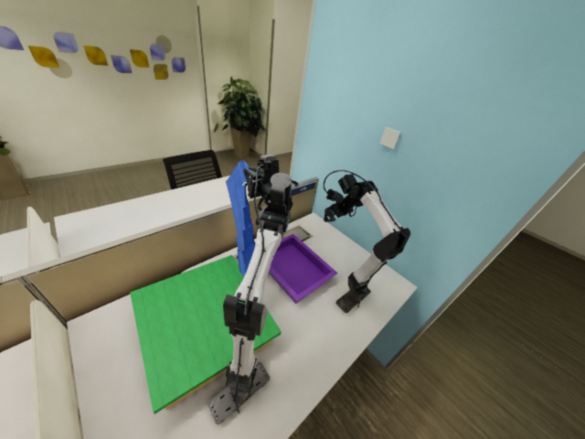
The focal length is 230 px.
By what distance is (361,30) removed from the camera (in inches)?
41.00

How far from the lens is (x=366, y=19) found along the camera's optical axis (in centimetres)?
101.3

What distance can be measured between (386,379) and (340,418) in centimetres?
43.8

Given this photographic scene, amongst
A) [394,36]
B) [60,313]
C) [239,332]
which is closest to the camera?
[239,332]

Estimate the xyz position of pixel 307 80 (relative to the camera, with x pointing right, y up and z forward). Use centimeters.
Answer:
(8.9, 82.0, 135.3)

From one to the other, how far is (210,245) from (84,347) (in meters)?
0.59

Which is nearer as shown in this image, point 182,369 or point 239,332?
point 239,332

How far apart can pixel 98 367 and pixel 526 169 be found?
1619 millimetres

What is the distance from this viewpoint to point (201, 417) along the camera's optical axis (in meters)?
0.71

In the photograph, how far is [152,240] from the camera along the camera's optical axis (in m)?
0.96

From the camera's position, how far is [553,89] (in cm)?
69.1

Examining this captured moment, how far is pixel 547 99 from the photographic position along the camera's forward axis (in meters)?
0.70

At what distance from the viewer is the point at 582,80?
64.7 cm

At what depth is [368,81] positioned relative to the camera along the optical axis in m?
1.09

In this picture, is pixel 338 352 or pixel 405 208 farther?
pixel 405 208

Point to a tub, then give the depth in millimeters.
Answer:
(302,274), 1201 millimeters

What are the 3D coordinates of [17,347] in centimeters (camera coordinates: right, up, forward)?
(-95.7, -44.4, 79.6)

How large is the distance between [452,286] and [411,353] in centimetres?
102.5
